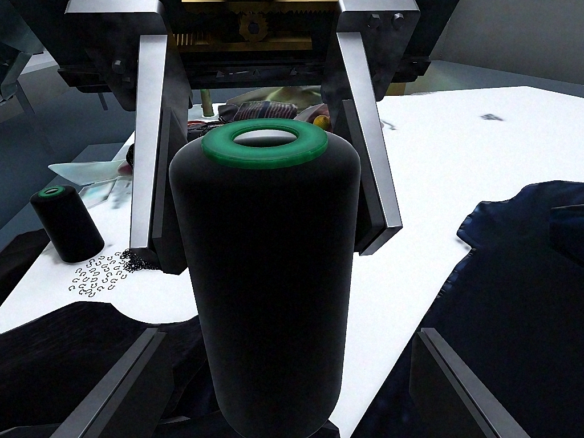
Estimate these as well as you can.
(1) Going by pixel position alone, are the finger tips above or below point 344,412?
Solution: Above.
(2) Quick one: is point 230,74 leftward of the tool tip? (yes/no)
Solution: Yes.
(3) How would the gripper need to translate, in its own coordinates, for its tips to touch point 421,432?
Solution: Right: 11.5 cm, then down: 17.7 cm, then forward: 11.4 cm.
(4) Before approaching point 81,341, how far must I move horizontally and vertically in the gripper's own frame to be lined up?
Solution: Left: 19.9 cm, then down: 11.1 cm.
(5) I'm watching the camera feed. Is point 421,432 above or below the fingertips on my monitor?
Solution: Below.
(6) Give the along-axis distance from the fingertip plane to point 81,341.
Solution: Approximately 14.9 cm.
